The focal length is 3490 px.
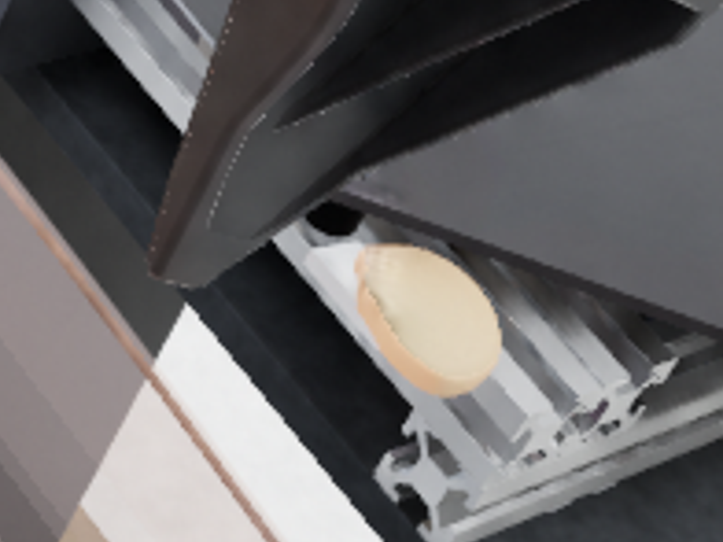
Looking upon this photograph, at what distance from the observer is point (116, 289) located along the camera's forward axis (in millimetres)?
1038

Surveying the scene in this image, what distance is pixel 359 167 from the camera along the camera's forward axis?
1.467 ft

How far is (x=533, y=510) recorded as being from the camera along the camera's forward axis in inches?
23.71

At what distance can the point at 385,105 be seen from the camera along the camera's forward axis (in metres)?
0.442

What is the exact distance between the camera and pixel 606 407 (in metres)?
0.587

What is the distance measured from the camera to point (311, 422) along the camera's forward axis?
605 millimetres

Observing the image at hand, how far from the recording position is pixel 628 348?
0.589 metres

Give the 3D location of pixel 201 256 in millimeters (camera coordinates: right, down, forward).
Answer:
(-21, -2, 449)

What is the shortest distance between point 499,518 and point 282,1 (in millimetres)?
213

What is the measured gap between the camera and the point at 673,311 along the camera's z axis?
577 millimetres

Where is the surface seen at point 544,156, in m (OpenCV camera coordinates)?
(0.031, -0.019, 0.593)

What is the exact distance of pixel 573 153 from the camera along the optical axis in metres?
0.596

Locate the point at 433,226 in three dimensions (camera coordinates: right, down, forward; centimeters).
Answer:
(1.2, -0.7, 57.0)
